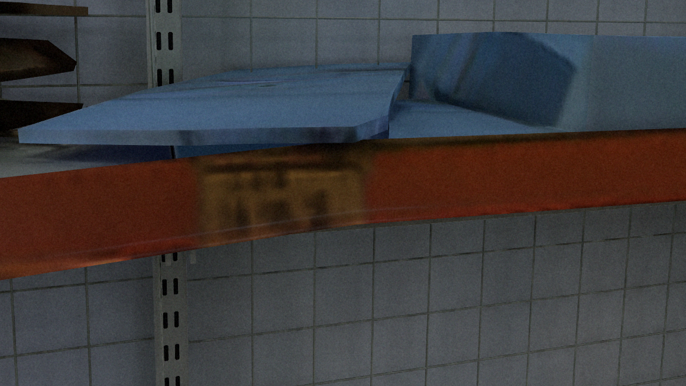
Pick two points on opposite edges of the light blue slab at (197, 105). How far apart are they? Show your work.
Actual size ≈ 20.6 cm
Edges: (78, 109), (394, 101)
Size in pixels = sqrt((394 - 78)^2 + (109 - 101)^2) = 316 px
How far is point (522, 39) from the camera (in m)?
0.437
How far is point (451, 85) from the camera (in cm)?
54.1
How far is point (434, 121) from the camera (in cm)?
41.7
